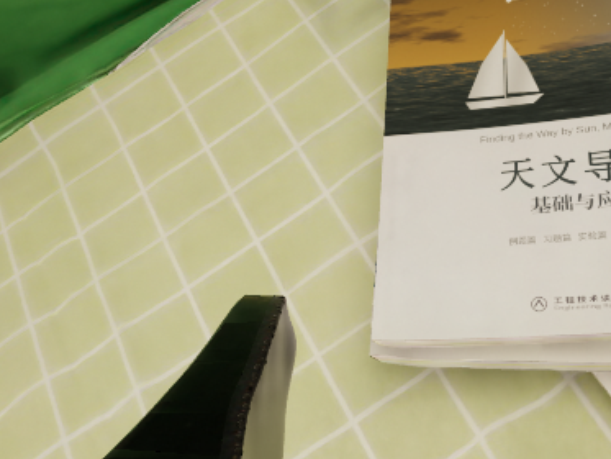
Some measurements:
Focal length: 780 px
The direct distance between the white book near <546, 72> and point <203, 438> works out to 333 millimeters.
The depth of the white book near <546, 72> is 371 millimeters.
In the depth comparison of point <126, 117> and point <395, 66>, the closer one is point <395, 66>.
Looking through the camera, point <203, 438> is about 78 millimeters away.
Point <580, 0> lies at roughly 379 millimeters from the camera.
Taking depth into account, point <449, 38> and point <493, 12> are 27 millimeters apart.
